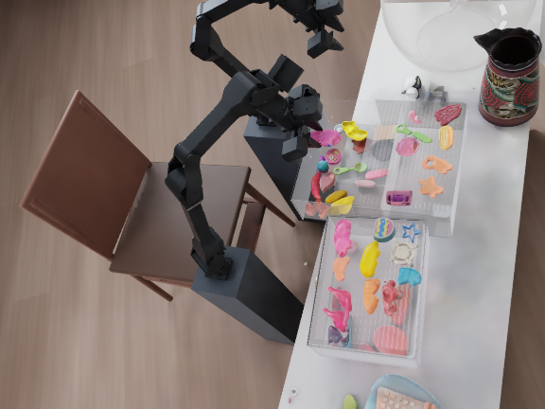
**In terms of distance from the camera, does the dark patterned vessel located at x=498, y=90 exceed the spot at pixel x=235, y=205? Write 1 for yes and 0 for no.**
0

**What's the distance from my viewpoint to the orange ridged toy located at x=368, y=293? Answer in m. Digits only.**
1.17

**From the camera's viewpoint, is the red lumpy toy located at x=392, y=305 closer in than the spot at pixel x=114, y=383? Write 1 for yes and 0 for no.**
1

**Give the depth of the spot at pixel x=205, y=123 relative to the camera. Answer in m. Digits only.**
1.10

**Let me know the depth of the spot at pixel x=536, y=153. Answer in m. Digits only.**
2.01

